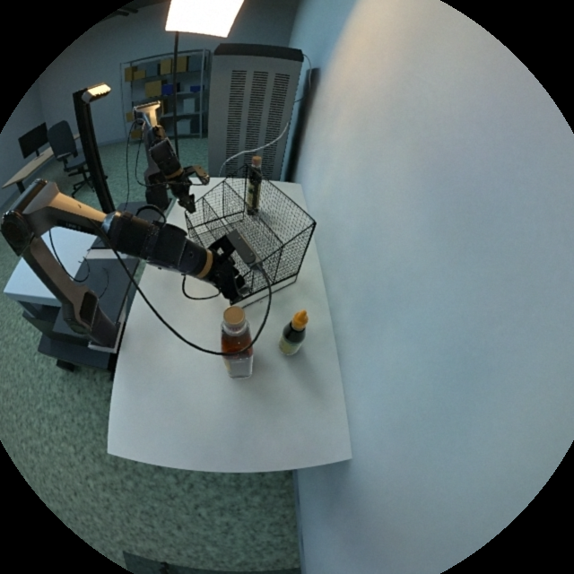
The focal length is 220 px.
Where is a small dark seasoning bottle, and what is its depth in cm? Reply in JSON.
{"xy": [292, 337], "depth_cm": 47.8}
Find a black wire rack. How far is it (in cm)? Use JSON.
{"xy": [276, 291], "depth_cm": 66.7}
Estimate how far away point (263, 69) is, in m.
0.71
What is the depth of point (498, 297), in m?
0.16
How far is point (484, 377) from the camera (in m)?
0.17
